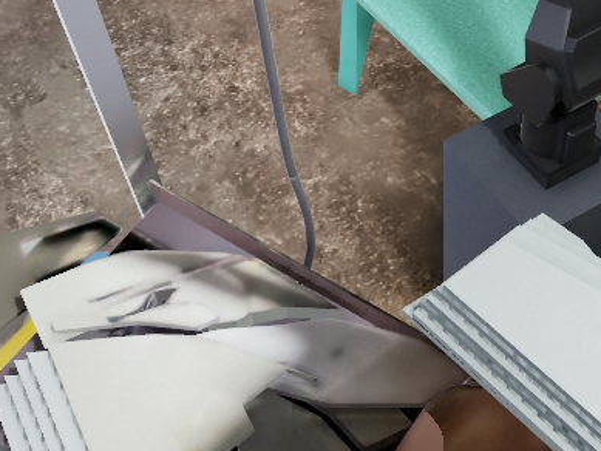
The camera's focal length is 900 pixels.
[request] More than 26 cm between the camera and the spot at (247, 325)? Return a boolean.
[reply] true
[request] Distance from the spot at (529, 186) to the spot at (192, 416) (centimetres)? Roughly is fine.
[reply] 43
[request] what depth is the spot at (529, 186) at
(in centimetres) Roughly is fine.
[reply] 79
